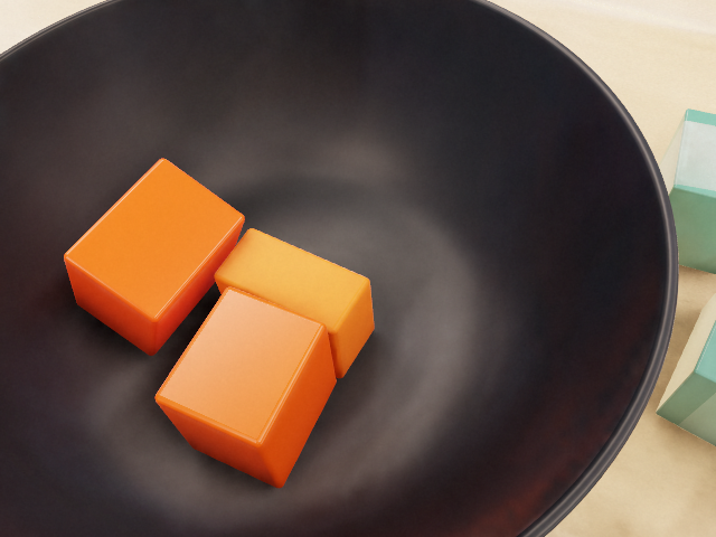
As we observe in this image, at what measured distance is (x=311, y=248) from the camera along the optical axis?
7.92 inches

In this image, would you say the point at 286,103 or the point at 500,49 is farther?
the point at 286,103

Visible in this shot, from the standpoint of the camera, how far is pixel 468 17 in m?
0.171

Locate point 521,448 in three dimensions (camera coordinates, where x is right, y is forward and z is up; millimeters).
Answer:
(36, 137, -39)

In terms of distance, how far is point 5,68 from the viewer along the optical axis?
163 mm

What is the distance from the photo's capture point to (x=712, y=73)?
244mm

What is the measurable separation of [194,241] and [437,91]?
0.085 metres

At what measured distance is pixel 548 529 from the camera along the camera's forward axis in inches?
3.63

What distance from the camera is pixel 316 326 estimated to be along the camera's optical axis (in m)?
0.146

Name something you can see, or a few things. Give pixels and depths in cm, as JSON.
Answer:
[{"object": "orange block", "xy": [156, 224], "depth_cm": 15.8}]

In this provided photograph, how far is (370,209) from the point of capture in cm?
20.6

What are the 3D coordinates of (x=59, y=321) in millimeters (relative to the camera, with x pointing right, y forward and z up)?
(-83, 176, -15)

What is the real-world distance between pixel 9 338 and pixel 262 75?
10.6 cm

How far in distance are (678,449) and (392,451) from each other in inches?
2.92

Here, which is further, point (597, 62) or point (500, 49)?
point (597, 62)

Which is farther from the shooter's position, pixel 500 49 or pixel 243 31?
pixel 243 31

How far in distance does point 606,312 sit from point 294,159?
115 mm

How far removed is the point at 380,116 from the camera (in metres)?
0.201
